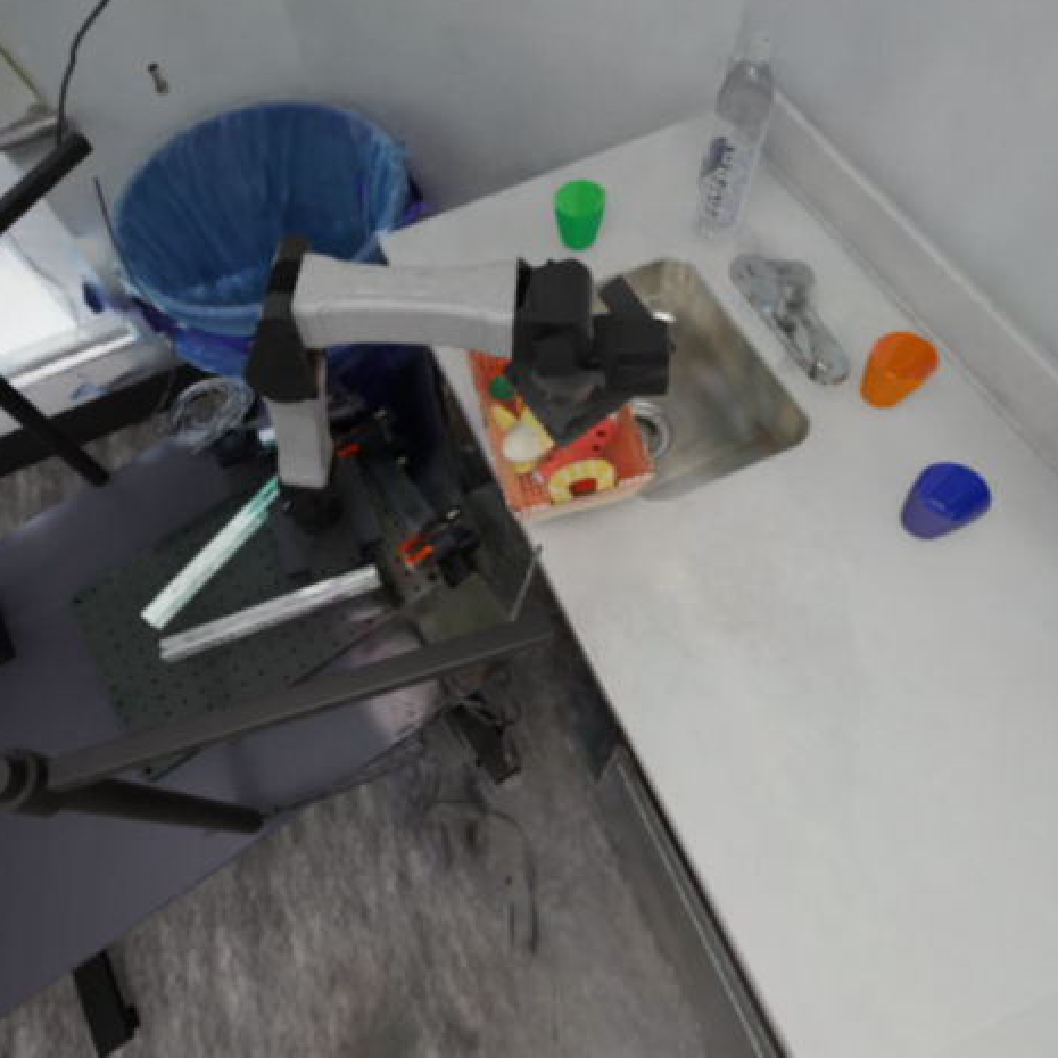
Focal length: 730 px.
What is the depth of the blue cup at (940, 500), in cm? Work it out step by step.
Actual size: about 7.9 cm
Opposite edges: (917, 476), (965, 525)
Size in the image = sqrt((965 - 917)^2 + (525 - 476)^2) = 69 px
Distance from the camera = focal length * actual size / size in the image = 730 * 7.9 / 69 = 83.6 cm
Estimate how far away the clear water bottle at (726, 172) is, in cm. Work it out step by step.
Actual size: about 25.5 cm
Opposite edges: (710, 240), (754, 63)
Size in the image = sqrt((754 - 710)^2 + (240 - 63)^2) = 182 px
Distance from the camera = focal length * actual size / size in the image = 730 * 25.5 / 182 = 102.3 cm
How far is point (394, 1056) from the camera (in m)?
1.443
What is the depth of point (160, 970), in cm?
155.8
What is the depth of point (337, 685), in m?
0.499
